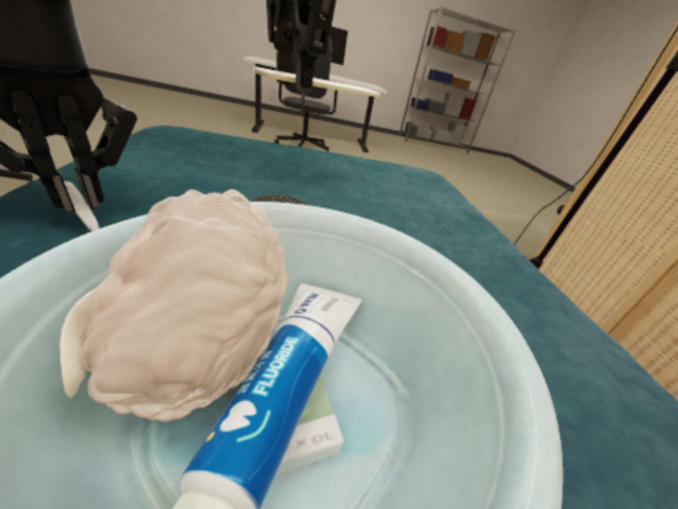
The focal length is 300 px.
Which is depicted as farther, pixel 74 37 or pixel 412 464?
pixel 74 37

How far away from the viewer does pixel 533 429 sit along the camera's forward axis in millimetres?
109

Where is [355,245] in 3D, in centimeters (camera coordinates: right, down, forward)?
(1.8, -0.5, 25.1)

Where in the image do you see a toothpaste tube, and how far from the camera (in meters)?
[316, 317], 0.201 meters

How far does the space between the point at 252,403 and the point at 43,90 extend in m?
0.317

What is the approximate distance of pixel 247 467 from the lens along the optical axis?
0.381ft

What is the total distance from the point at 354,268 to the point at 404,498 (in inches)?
6.38

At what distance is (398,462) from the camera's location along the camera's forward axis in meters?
0.176

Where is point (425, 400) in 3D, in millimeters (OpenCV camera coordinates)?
(65, 106, 200)

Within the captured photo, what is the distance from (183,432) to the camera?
17.9cm

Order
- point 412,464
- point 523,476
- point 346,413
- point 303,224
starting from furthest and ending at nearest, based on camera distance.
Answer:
point 303,224, point 346,413, point 412,464, point 523,476

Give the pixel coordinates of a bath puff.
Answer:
(171, 295)

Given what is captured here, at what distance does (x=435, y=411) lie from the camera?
7.35 inches

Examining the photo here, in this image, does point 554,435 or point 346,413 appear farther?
point 346,413

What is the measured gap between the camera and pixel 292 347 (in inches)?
6.79

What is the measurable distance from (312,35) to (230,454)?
1.372 ft

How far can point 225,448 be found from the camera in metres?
0.120

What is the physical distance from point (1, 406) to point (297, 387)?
0.109 meters

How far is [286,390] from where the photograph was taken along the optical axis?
0.149 m
